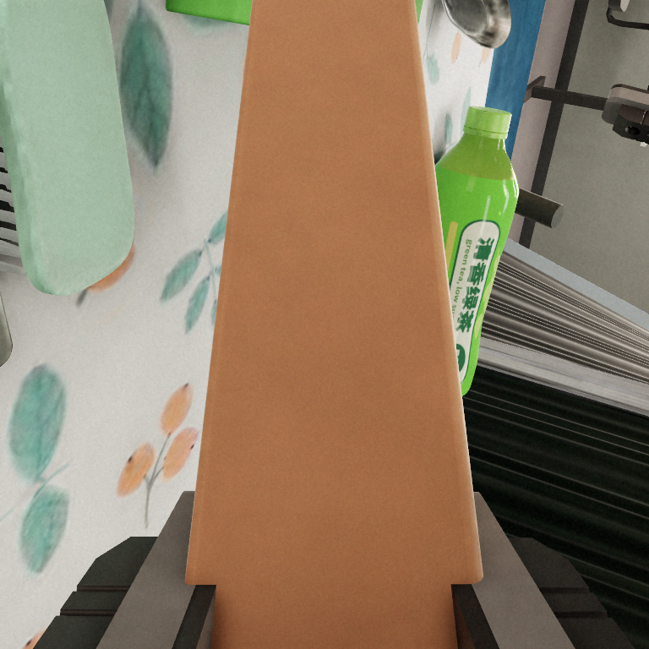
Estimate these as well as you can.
1. Could you check if the point at 186,144 is closer to the camera than 10 cm? Answer yes or no.
no
2. What's the 3D distance the point at 389,367 to the point at 409,225?
1.9 cm
3. Judging from the image, how far is the point at 16,102 from the point at 96,117?
Roughly 2.4 cm in a straight line.
4. Which of these two is further from the camera: the point at 80,515, the point at 409,225?
the point at 80,515
5. What's the distance to the point at 16,102 from the camera position?
The depth is 16.0 cm.
6. Can you tell how far the point at 389,367 is from the camera?
Approximately 7.0 cm.
7. Is the point at 433,209 in front of the point at 96,117, as seen from the camera? Answer yes or no.
yes
